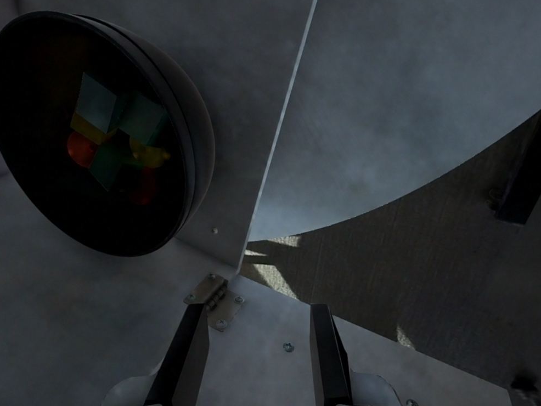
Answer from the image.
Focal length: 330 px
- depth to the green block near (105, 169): 269mm
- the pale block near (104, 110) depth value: 231mm
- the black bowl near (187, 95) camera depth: 209mm
